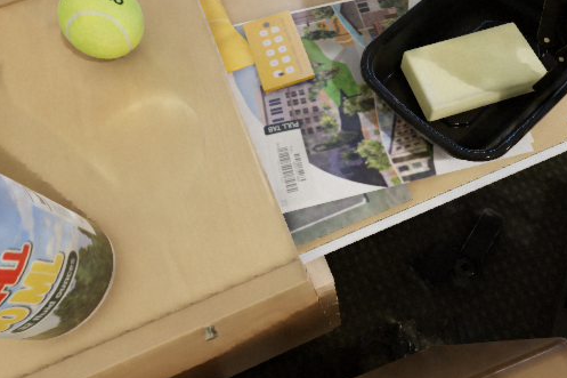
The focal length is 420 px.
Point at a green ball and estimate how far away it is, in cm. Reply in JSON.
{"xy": [98, 18], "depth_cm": 33.6}
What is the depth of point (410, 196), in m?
0.35
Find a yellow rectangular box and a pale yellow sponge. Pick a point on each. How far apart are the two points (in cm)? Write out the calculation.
Yellow rectangular box: pixel (282, 56), depth ≈ 41.2 cm
Pale yellow sponge: pixel (432, 75), depth ≈ 37.0 cm
Offset across the image ≈ 14.1 cm
Depth offset = 41.2 − 37.0 = 4.2 cm
Straight-line distance = √(offset across the image² + depth offset²) = √(14.1² + 4.2²) = 14.7 cm
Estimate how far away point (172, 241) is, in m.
0.31
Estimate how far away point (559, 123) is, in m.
0.38
